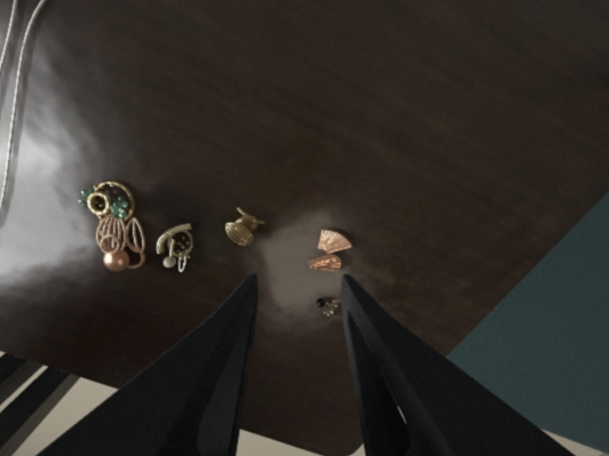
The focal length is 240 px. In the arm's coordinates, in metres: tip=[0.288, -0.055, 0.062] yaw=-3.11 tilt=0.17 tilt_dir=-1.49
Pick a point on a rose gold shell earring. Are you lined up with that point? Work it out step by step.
Rose gold shell earring: at (333, 242)
Going straight down, the gripper lands at: (299, 234)
Error right in the picture ≈ 0.022 m
Error up in the picture ≈ -0.005 m
Picture right, in the arm's axes = (cos(yaw), sin(yaw)) = (cos(-3.11), sin(-3.11)) = (-1.000, -0.032)
Picture up, in the arm's axes = (-sin(yaw), cos(yaw)) = (0.032, -1.000)
Move = error right * picture right + error up * picture up = 0.022 * (-1.000, -0.032) + (-0.005) * (0.032, -1.000) = (-0.022, 0.004) m
Target = tip + move = (0.288, -0.055) + (-0.022, 0.004) = (0.266, -0.051) m
Length of the move = sqrt((-0.022)^2 + 0.004^2) = 0.022 m
Lined up (within 0.02 m)? 0.022 >= 0.02, so no
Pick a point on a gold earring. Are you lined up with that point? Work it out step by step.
Gold earring: at (247, 224)
Going straight down, the gripper lands at: (299, 234)
Error right in the picture ≈ -0.034 m
Error up in the picture ≈ 0.008 m
Picture right, in the arm's axes = (cos(yaw), sin(yaw)) = (cos(-3.11), sin(-3.11)) = (-1.000, -0.032)
Picture up, in the arm's axes = (-sin(yaw), cos(yaw)) = (0.032, -1.000)
Move = error right * picture right + error up * picture up = -0.034 * (-1.000, -0.032) + 0.008 * (0.032, -1.000) = (0.034, -0.007) m
Target = tip + move = (0.288, -0.055) + (0.034, -0.007) = (0.322, -0.062) m
Length of the move = sqrt(0.034^2 + (-0.007)^2) = 0.035 m
Lined up (within 0.02 m)? 0.035 >= 0.02, so no
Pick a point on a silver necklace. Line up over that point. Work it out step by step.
Silver necklace: at (34, 15)
Going straight down, the gripper lands at: (299, 234)
Error right in the picture ≈ -0.135 m
Error up in the picture ≈ 0.122 m
Picture right, in the arm's axes = (cos(yaw), sin(yaw)) = (cos(-3.11), sin(-3.11)) = (-1.000, -0.032)
Picture up, in the arm's axes = (-sin(yaw), cos(yaw)) = (0.032, -1.000)
Move = error right * picture right + error up * picture up = -0.135 * (-1.000, -0.032) + 0.122 * (0.032, -1.000) = (0.139, -0.118) m
Target = tip + move = (0.288, -0.055) + (0.139, -0.118) = (0.427, -0.173) m
Length of the move = sqrt(0.139^2 + (-0.118)^2) = 0.182 m
Lined up to begin with (within 0.02 m)? 0.182 >= 0.02, so no
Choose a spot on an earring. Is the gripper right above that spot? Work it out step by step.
Earring: at (118, 207)
Going straight down, the gripper lands at: (299, 234)
Error right in the picture ≈ -0.110 m
Error up in the picture ≈ 0.022 m
Picture right, in the arm's axes = (cos(yaw), sin(yaw)) = (cos(-3.11), sin(-3.11)) = (-1.000, -0.032)
Picture up, in the arm's axes = (-sin(yaw), cos(yaw)) = (0.032, -1.000)
Move = error right * picture right + error up * picture up = -0.110 * (-1.000, -0.032) + 0.022 * (0.032, -1.000) = (0.111, -0.018) m
Target = tip + move = (0.288, -0.055) + (0.111, -0.018) = (0.399, -0.073) m
Length of the move = sqrt(0.111^2 + (-0.018)^2) = 0.112 m
Lined up (within 0.02 m)? 0.112 >= 0.02, so no
